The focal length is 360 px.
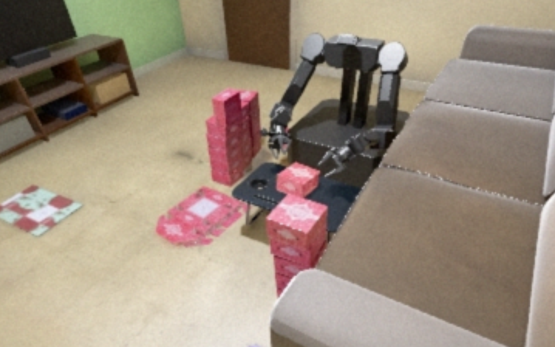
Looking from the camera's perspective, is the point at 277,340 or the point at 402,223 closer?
the point at 277,340

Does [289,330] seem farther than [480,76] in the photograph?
No

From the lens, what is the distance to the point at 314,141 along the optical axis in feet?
6.757

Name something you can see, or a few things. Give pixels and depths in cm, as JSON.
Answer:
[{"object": "patterned box", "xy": [283, 226], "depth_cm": 105.2}, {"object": "pink box blank", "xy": [203, 208], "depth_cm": 195.0}, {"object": "lap table", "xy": [251, 183], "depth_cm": 175.7}]

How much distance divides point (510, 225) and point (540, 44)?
1.570m

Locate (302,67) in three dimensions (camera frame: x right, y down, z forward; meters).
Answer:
(0.128, -0.518, 1.983)

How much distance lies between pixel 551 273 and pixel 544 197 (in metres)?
0.559

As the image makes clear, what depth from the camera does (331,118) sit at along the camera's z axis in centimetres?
229.5

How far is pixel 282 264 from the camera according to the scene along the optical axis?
1.152 metres

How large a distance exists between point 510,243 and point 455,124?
2.397ft

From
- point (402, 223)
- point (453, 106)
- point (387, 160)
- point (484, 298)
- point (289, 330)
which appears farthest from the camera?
point (453, 106)

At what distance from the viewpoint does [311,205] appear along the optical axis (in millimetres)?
1120

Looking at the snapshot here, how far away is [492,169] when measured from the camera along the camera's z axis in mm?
1360

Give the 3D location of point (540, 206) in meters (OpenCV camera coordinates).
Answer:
(0.869, 0.126, 1.212)

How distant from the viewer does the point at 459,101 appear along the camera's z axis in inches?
74.71

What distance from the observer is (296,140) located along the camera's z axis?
2.104 metres

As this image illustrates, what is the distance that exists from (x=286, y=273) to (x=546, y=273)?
0.691 metres

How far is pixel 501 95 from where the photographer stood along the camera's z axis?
191.0 centimetres
